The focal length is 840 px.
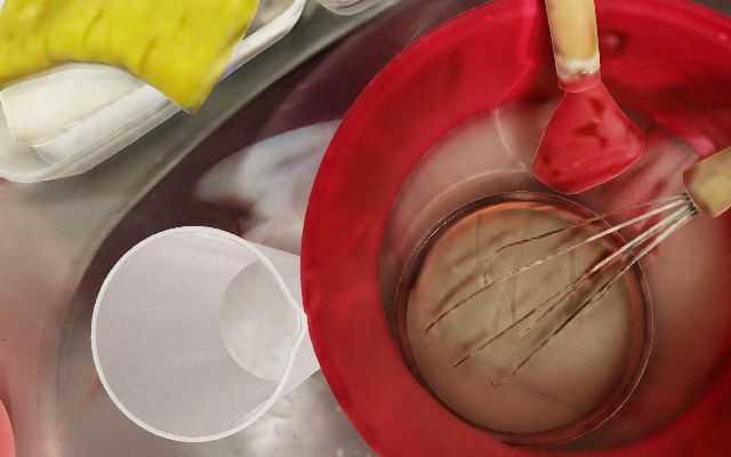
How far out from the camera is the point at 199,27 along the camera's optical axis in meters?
0.339

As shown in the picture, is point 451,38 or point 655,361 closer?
point 451,38

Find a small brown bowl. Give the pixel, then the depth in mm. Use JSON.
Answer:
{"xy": [463, 211], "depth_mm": 414}

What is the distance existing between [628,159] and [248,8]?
18.2 cm

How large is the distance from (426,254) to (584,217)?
0.079m

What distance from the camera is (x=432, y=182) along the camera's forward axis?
43.0 centimetres

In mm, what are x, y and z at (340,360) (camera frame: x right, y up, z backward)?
(-10, -54, -346)

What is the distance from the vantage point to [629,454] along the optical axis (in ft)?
1.246

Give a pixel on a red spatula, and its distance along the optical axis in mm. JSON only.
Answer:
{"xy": [571, 144], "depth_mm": 380}

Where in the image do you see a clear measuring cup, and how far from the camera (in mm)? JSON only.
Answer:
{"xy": [169, 366], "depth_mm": 388}

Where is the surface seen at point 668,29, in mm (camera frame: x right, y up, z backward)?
(123, 81, -340)

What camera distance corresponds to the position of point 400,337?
41.6cm

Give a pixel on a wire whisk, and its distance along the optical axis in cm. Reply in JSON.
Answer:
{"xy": [713, 200], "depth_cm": 32.6}

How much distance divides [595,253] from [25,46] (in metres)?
0.277

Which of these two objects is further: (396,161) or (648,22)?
(396,161)

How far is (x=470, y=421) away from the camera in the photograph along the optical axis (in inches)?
16.19

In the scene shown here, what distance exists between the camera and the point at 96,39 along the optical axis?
34.1cm

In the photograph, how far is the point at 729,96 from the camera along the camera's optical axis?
1.166 feet

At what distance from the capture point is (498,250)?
15.84 inches

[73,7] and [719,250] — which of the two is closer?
[73,7]

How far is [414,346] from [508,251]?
0.067m
